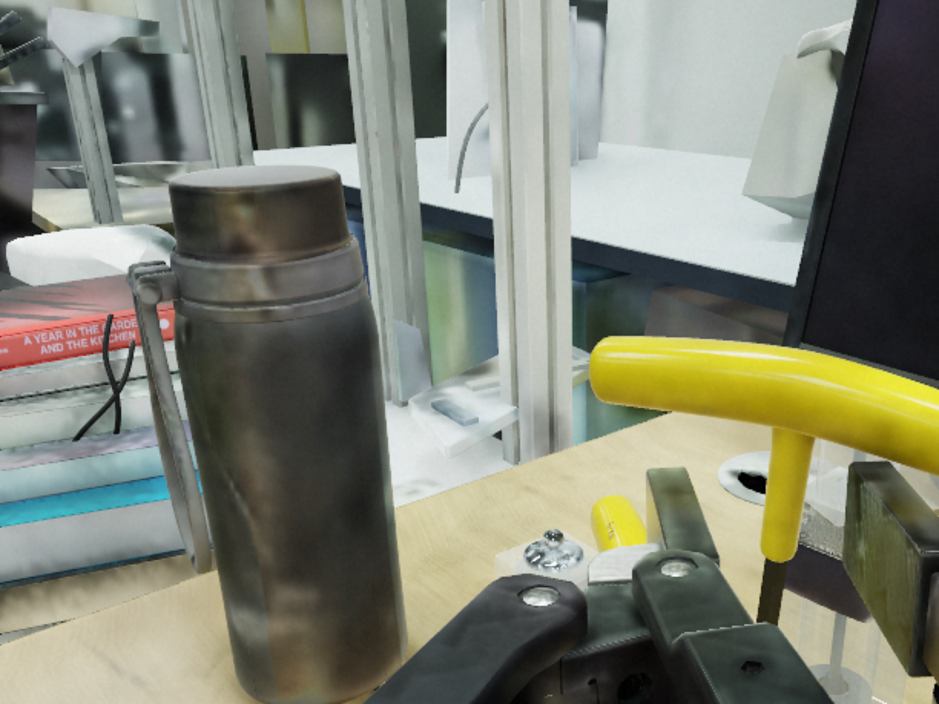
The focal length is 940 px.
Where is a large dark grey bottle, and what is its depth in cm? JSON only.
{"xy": [315, 428], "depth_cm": 38.1}
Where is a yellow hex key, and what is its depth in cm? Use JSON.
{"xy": [841, 405], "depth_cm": 16.8}
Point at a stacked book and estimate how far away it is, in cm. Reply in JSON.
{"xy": [17, 417], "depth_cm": 60.5}
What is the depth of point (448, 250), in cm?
136.1
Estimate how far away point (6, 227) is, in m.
1.15
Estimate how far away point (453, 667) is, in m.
0.11
